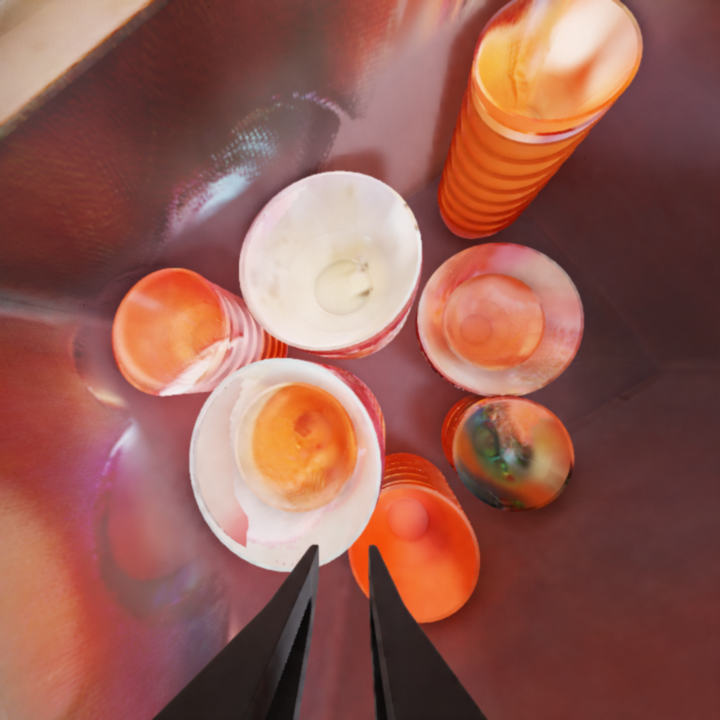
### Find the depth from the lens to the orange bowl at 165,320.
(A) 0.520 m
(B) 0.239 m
B

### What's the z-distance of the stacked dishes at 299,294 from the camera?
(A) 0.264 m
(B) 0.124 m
A

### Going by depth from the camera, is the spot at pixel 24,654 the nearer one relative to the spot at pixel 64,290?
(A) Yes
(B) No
A

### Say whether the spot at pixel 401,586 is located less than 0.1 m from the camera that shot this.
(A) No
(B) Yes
A

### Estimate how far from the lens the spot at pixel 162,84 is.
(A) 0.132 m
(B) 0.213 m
A

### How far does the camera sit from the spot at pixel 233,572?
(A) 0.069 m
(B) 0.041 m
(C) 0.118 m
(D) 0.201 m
D

